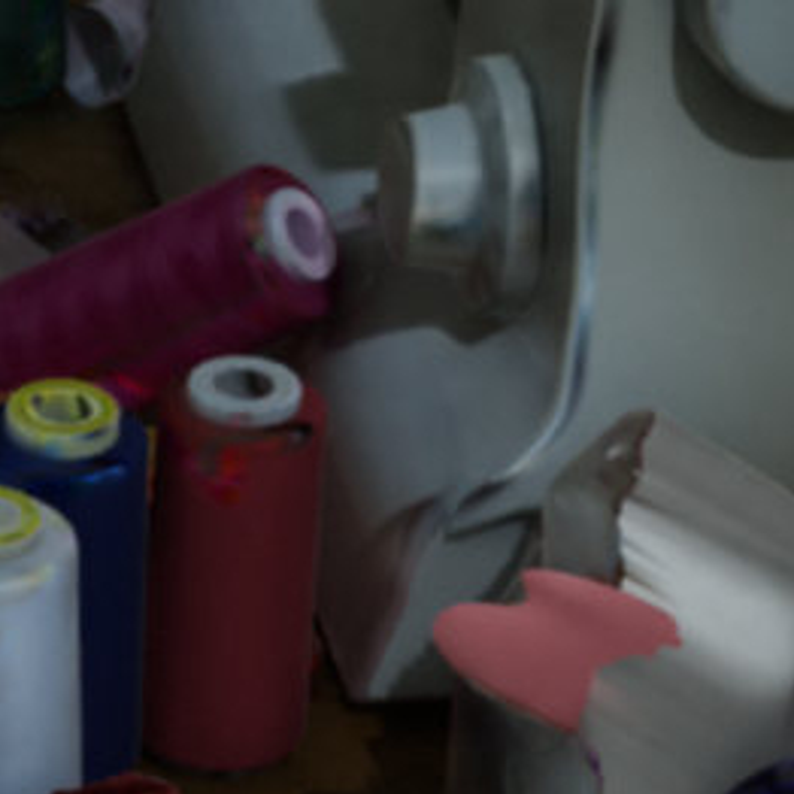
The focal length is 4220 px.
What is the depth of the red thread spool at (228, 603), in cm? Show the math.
Actual size ≈ 11.6 cm
Opposite edges: (216, 778), (245, 357)
Size in the image = √((245 - 216)² + (778 - 357)²) = 422 px
Distance = focal length · actual size / size in the image = 4220 · 11.6 / 422 = 116.0 cm
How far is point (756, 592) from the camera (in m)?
1.012
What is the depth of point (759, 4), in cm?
104.8
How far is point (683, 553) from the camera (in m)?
1.010
